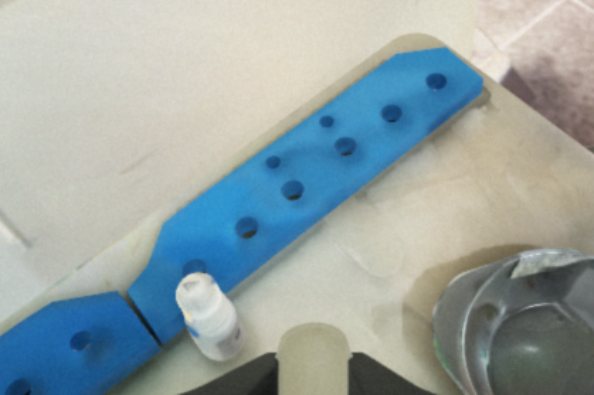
Does the blue rack at (x=238, y=198) lie on the left-hand or right-hand side of the gripper? Use a full sentence.
Answer:
Relative to the end effector, the blue rack at (x=238, y=198) falls on the left.
State the lateral offset of the steel bowl at (x=566, y=337) with respect to the gripper tips. Give it in mm. Use a full sentence.
Answer:
For the fingers to line up with the steel bowl at (x=566, y=337), the hand should shift 108 millimeters right.
Do you know how far the fingertips are from the dropper bottle at (x=220, y=337)? Give it in mm. Use a full sentence.
Answer:
From the fingertips, the distance to the dropper bottle at (x=220, y=337) comes to 209 millimeters.
Would a 100 millimeters advance of the TCP along its approach vector fall short of the blue rack at (x=238, y=198)?
Answer:
yes
The steel bowl at (x=566, y=337): how far in front of the fingers, along the direction the hand points? Give it in mm. Use a full sentence.
Answer:
The approach-axis offset between the TCP and the steel bowl at (x=566, y=337) is 200 millimeters.
